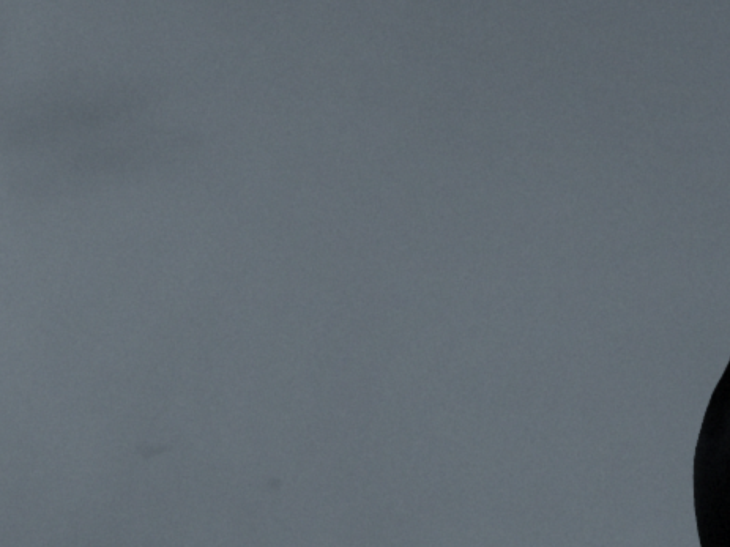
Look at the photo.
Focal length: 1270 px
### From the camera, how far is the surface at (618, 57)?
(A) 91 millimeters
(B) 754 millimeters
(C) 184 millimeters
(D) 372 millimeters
(D)

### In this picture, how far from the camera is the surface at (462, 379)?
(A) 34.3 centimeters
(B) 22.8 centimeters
(A)

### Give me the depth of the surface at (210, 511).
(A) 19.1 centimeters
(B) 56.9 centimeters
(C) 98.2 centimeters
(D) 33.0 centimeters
(D)

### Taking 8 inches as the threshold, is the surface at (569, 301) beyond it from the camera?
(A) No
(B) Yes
(B)

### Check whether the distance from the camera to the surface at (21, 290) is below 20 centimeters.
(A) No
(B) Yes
(A)

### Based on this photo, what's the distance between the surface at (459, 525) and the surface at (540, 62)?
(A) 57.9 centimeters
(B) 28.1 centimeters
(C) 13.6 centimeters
(C)

